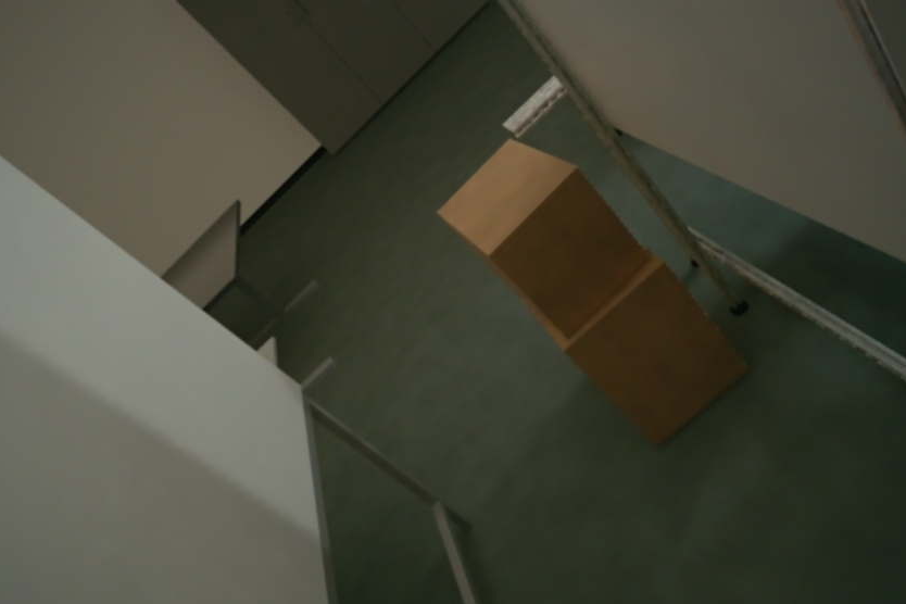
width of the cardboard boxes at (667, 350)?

Approx. 1.0 feet.

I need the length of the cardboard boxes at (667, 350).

Approx. 2.9 feet.

